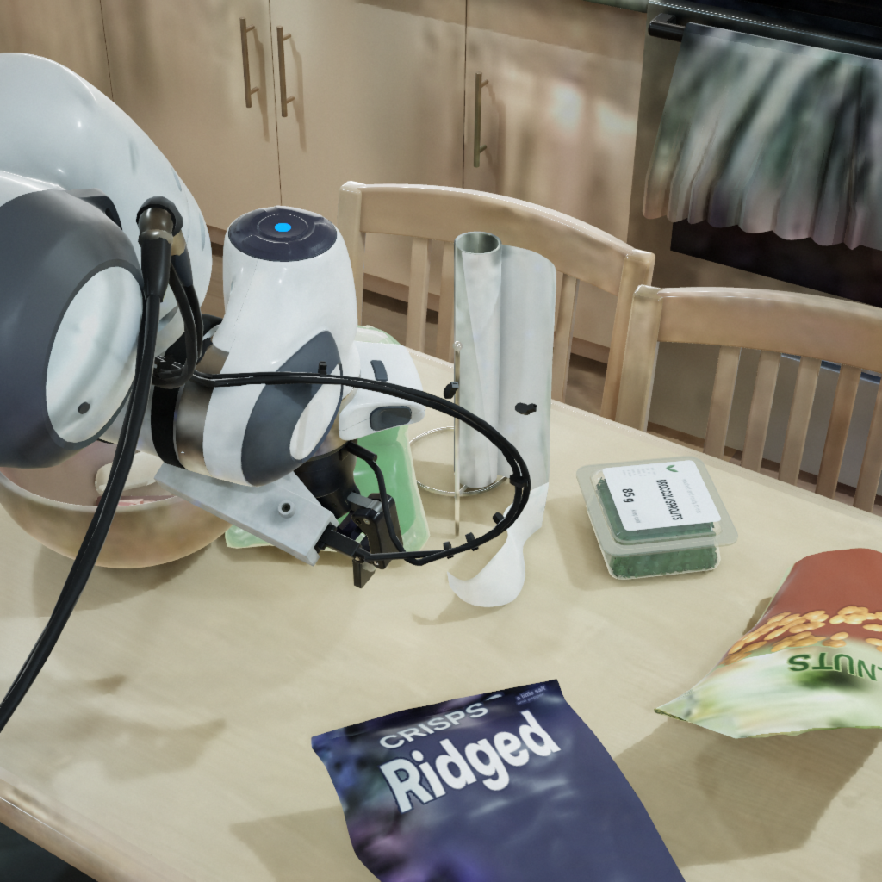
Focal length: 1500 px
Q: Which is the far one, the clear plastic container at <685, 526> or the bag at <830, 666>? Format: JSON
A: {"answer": "clear plastic container"}
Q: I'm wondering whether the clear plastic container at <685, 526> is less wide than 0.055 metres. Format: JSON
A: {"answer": false}
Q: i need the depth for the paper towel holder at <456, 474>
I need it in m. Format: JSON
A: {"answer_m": 1.44}
